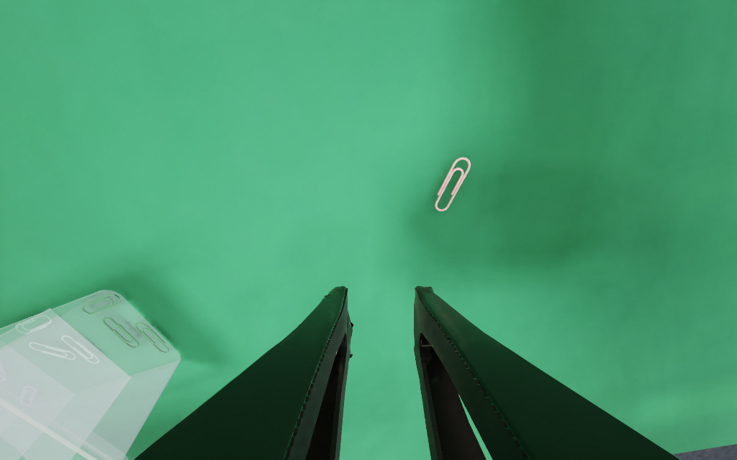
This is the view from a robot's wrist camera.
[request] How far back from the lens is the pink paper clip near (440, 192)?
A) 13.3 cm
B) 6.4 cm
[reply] A
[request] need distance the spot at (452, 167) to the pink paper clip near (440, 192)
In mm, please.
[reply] 13 mm
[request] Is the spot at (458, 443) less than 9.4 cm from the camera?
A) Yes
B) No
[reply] A
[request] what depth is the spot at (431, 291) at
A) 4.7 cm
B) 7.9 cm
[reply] B
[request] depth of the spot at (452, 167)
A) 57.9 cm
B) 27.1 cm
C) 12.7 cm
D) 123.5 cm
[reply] C
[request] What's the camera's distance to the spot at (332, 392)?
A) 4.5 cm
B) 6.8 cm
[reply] B
